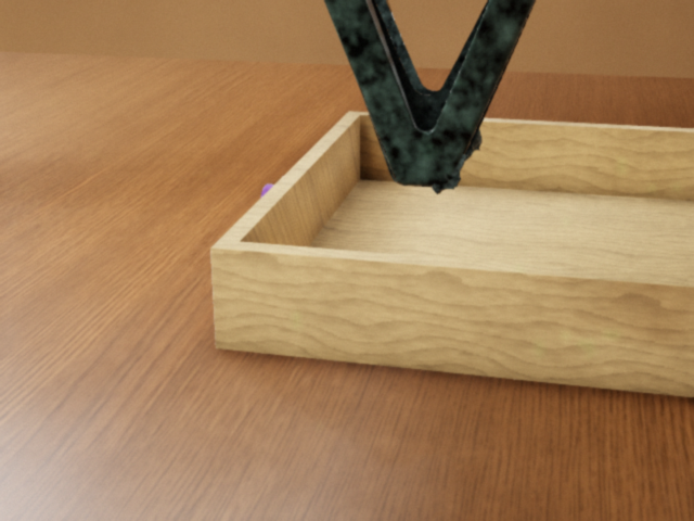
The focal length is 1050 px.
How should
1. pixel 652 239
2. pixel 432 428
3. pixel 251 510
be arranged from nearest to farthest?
pixel 251 510 < pixel 432 428 < pixel 652 239

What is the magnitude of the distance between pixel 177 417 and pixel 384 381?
0.07 m

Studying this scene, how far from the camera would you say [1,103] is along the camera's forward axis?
0.75 m

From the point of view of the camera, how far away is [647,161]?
1.710ft

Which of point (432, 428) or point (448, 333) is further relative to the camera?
point (448, 333)

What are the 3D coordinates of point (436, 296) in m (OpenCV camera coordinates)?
(0.030, 0.012, 0.351)

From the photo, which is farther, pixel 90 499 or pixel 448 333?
pixel 448 333

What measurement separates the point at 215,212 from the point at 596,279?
0.24m

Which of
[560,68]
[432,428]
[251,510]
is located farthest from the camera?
[560,68]

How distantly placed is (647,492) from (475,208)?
0.24 metres

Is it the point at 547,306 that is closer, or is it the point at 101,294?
the point at 547,306

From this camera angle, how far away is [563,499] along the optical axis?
0.29 meters

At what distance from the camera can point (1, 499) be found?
0.953 ft

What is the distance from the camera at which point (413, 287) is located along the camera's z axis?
0.35 meters

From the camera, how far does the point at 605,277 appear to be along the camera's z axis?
337mm

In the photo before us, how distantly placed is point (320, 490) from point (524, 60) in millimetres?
623

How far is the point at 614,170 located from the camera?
52.7 cm

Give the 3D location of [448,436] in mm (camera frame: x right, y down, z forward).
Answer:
(31, 54, 321)

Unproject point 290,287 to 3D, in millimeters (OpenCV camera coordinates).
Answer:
(-20, 9, 362)

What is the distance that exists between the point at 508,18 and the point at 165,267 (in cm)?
24.0

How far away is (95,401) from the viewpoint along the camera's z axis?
13.50 inches

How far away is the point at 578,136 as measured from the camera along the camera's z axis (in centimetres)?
52.5

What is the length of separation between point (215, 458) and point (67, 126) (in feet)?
1.42
